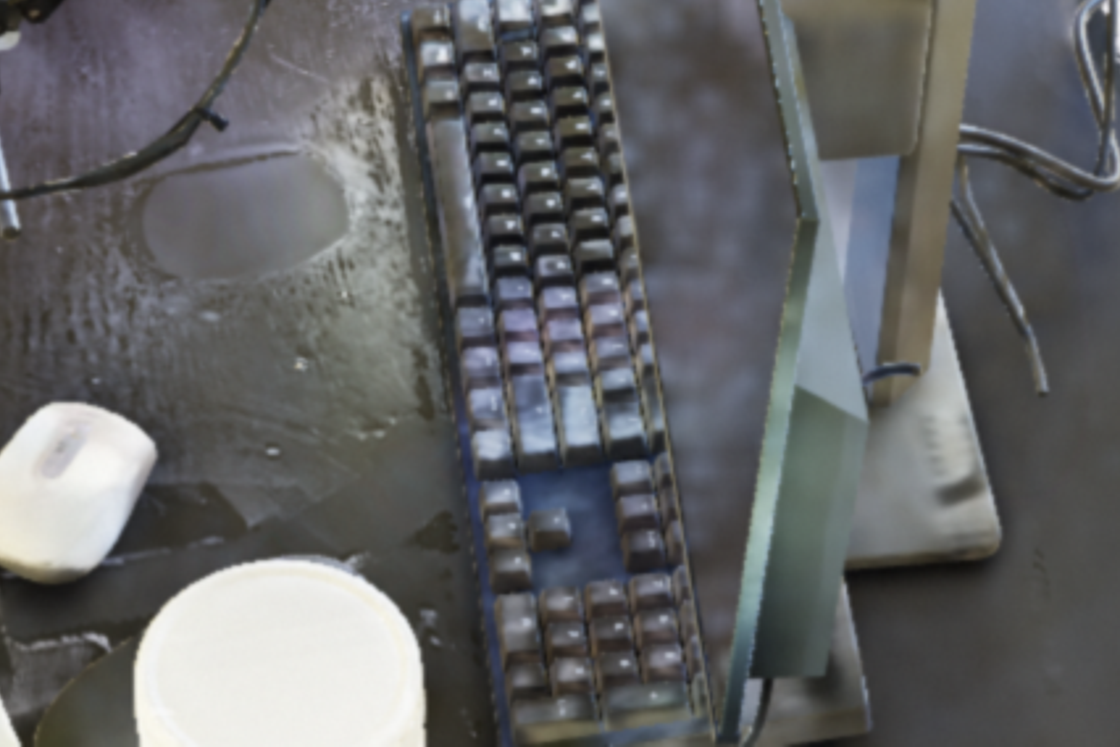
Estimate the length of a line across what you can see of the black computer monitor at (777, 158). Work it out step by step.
Real span ≈ 14.8 cm
Opposite edges: (625, 183), (959, 130)
Apparent span = √((959 − 625)² + (183 − 130)²) = 338 px
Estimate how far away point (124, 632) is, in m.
2.383
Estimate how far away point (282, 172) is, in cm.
256.5
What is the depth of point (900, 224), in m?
2.356
